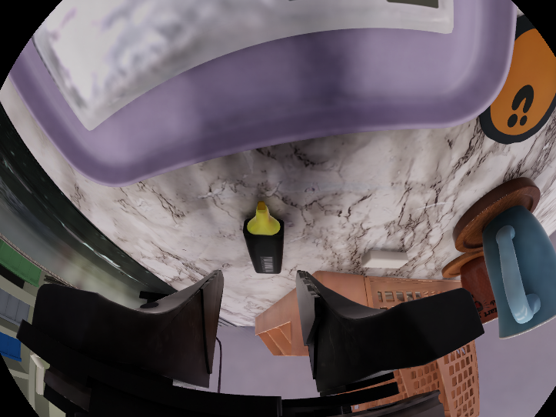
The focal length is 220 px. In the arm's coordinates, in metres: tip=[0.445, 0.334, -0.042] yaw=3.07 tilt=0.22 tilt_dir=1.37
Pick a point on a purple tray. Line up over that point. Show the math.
Purple tray: pixel (286, 81)
Spot straight below the gripper: (263, 241)
Error right in the picture ≈ 0.011 m
Error up in the picture ≈ 0.101 m
Picture right, in the arm's axes = (cos(yaw), sin(yaw)) = (cos(3.07), sin(3.07)) = (-0.997, 0.072)
Picture up, in the arm's axes = (-sin(yaw), cos(yaw)) = (-0.072, -0.997)
Move = error right * picture right + error up * picture up = 0.011 * (-0.997, 0.072) + 0.101 * (-0.072, -0.997) = (-0.018, -0.100) m
New position = tip + move = (0.445, 0.334) + (-0.018, -0.100) = (0.427, 0.234) m
Distance to move = sqrt((-0.018)^2 + (-0.100)^2) = 0.102 m
Lined up to begin with (within 0.02 m)? 0.102 >= 0.02, so no
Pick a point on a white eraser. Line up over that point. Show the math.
White eraser: pixel (379, 258)
Spot straight below the gripper: (263, 241)
Error right in the picture ≈ 0.101 m
Error up in the picture ≈ -0.038 m
Picture right, in the arm's axes = (cos(yaw), sin(yaw)) = (cos(3.07), sin(3.07)) = (-0.997, 0.072)
Picture up, in the arm's axes = (-sin(yaw), cos(yaw)) = (-0.072, -0.997)
Move = error right * picture right + error up * picture up = 0.101 * (-0.997, 0.072) + (-0.038) * (-0.072, -0.997) = (-0.098, 0.045) m
New position = tip + move = (0.445, 0.334) + (-0.098, 0.045) = (0.347, 0.379) m
Distance to move = sqrt((-0.098)^2 + 0.045^2) = 0.108 m
Lined up to begin with (within 0.02 m)? 0.108 >= 0.02, so no
